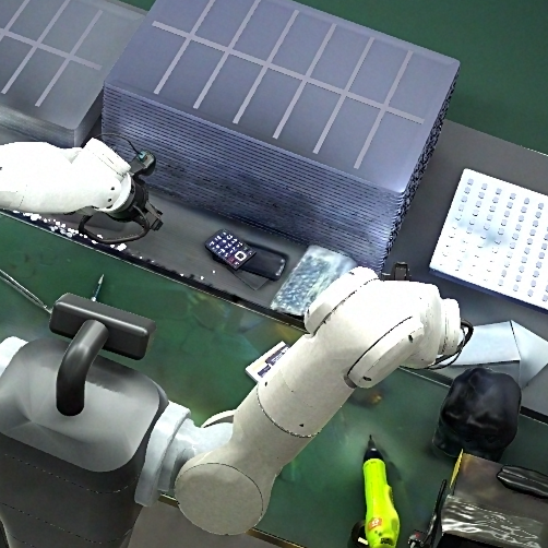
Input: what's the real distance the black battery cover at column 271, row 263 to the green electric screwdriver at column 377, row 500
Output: 0.48 meters
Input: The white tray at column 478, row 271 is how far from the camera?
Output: 2.49 meters
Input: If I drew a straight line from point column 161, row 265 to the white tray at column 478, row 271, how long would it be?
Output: 0.54 meters
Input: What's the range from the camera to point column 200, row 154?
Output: 2.42 meters
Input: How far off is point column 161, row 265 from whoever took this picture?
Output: 2.44 meters
